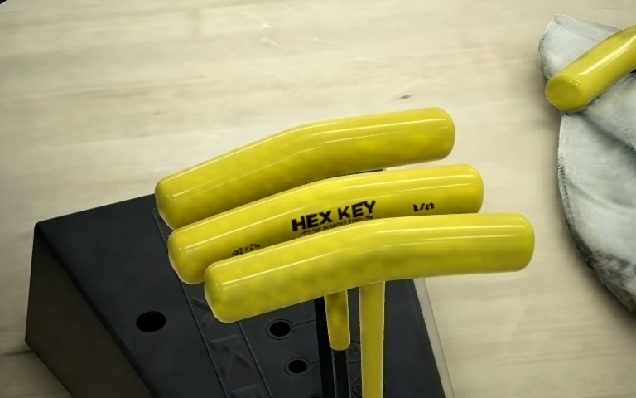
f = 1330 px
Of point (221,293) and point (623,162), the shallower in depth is point (221,293).
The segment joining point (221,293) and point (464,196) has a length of 6.7 cm.
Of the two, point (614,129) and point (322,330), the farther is point (614,129).
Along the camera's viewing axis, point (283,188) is 33.1 cm out.
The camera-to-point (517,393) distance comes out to 43.7 cm.
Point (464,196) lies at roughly 32.7 cm from the camera.
